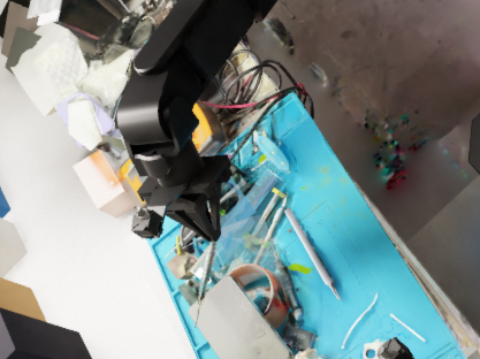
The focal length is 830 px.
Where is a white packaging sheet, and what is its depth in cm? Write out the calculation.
Pixel: (38, 71)
Edge pixels: (26, 92), (76, 36)
Apparent span = √((76 − 26)² + (92 − 36)²) = 75 px
Physical span ≈ 12.5 cm
Distance from the camera = focal length × physical span ÷ apparent span = 830 × 12.5 ÷ 75 = 138.3 cm
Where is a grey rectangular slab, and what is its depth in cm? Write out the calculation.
Pixel: (244, 356)
Edge pixels: (215, 352), (264, 315)
Apparent span = √((264 − 215)² + (352 − 315)²) = 61 px
Physical span ≈ 7.9 cm
Distance from the camera = focal length × physical span ÷ apparent span = 830 × 7.9 ÷ 61 = 107.5 cm
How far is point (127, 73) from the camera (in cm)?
131.1
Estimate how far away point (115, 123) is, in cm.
129.4
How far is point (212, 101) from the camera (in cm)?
125.4
